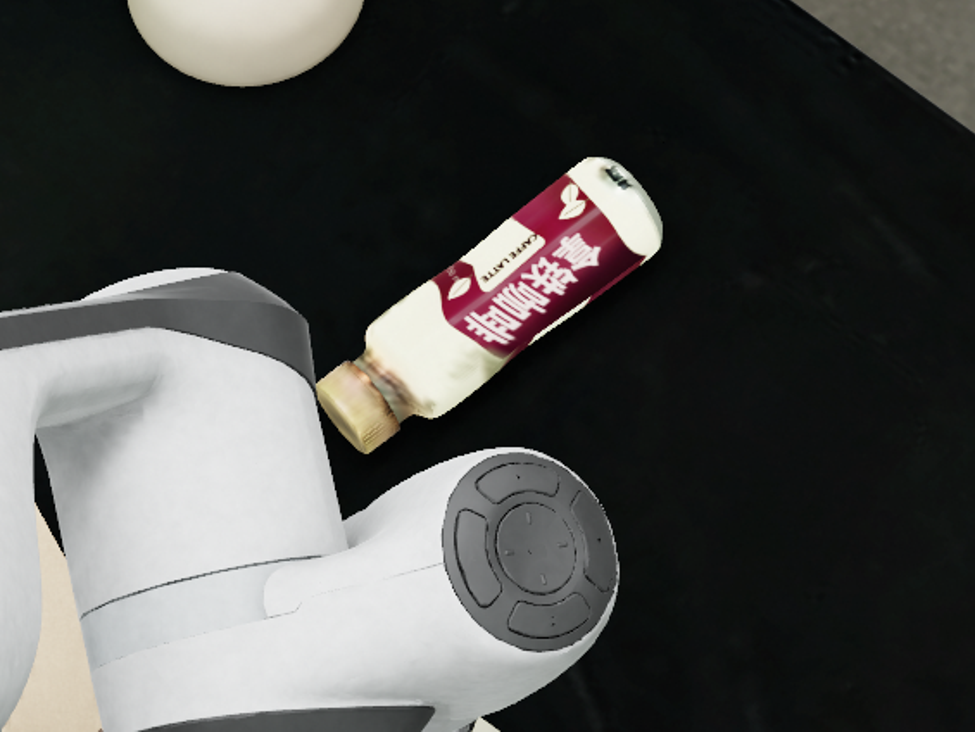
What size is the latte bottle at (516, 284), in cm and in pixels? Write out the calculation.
Physical size ~ 15.5 cm
Endpoints: (378, 390), (643, 188)
Size in the image = sqrt((643 - 378)**2 + (390 - 188)**2) = 333 px
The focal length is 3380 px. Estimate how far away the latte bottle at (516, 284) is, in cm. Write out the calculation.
Depth = focal length * physical size / size in the image = 3380 * 15.5 / 333 = 157.3 cm
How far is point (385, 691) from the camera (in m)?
1.139
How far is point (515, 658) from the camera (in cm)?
112.8
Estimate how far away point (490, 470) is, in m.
1.141
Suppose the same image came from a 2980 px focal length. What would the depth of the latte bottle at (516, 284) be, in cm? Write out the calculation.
Depth = focal length * physical size / size in the image = 2980 * 15.5 / 333 = 138.7 cm
